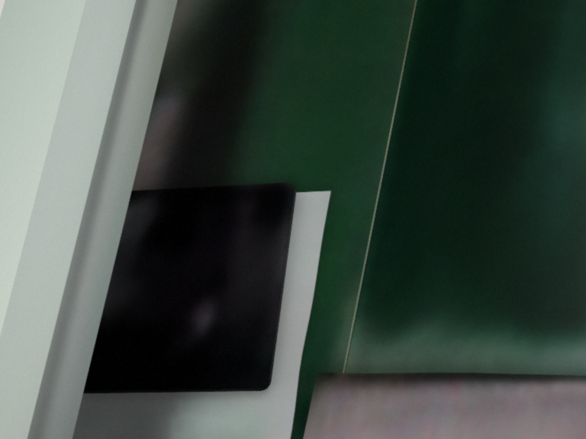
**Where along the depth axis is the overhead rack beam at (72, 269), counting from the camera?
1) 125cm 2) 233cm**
1

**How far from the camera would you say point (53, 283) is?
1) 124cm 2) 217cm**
1

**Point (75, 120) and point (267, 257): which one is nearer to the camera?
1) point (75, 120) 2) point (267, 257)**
1

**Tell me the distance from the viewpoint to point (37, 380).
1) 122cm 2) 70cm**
1

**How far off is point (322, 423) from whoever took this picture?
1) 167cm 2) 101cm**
1

